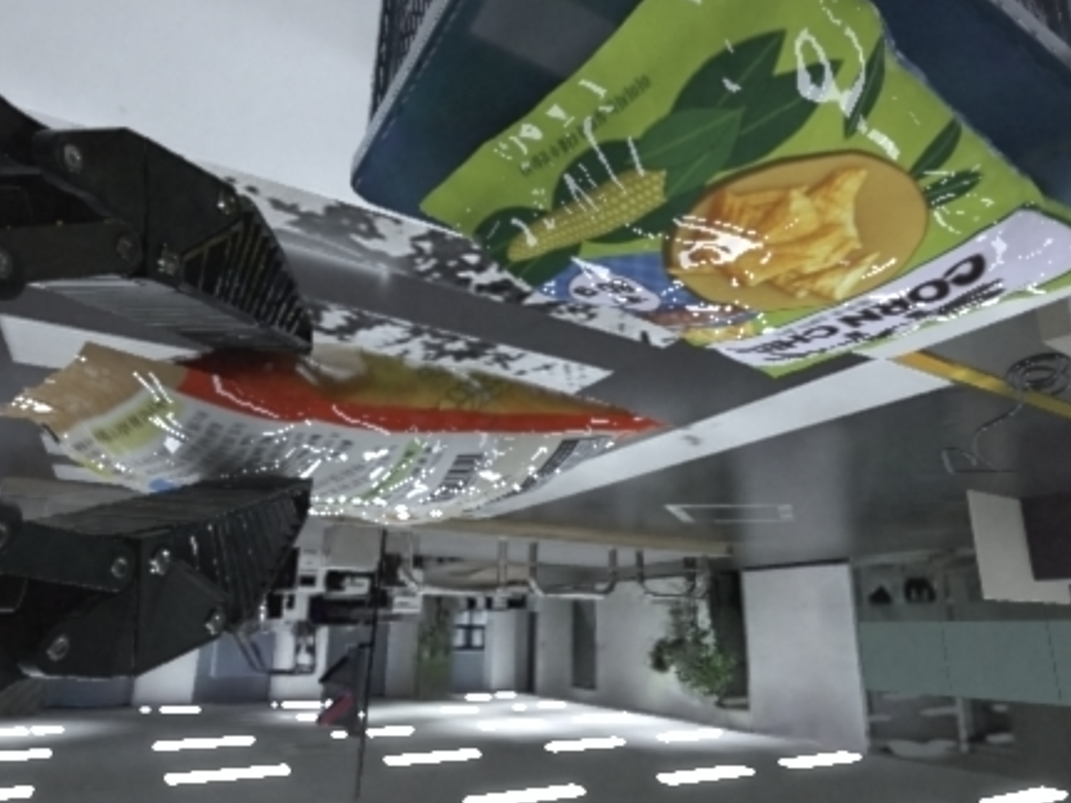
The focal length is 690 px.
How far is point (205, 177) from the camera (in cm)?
13.7
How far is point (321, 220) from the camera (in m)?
1.93
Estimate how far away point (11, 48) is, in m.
0.43
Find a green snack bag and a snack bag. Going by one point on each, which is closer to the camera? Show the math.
Green snack bag: at (826, 142), depth ≈ 19.4 cm
Snack bag: at (304, 408), depth ≈ 16.6 cm
Compare the depths: 16.6 < 19.4
Closer to the camera: snack bag
